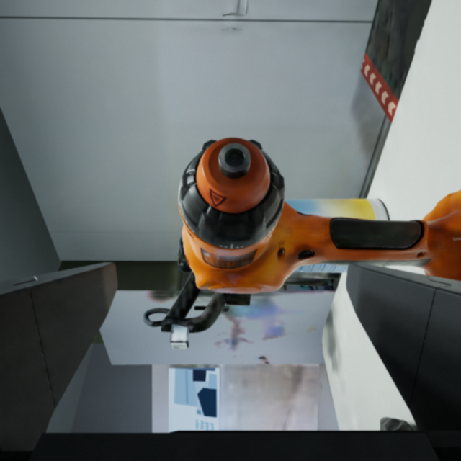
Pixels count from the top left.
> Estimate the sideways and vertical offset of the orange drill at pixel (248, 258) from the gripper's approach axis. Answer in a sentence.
The sideways and vertical offset from the gripper's axis to the orange drill at pixel (248, 258) is 1.0 cm to the right and 3.0 cm down.
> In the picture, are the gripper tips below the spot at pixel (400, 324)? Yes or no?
No.
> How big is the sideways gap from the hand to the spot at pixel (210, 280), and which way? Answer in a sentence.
To line the gripper up with the spot at pixel (210, 280), it needs to move 1.3 cm to the left.
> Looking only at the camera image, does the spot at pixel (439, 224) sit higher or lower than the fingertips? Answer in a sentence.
In the camera image, the spot at pixel (439, 224) appears higher than the fingertips.
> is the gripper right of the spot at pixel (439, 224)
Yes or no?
No.
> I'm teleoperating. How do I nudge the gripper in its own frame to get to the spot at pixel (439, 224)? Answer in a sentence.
The hand-frame displacement from the fingertips to the spot at pixel (439, 224) is 14.1 cm to the right, 2.8 cm down and 12.1 cm forward.
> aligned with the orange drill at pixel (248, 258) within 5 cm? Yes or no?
Yes.
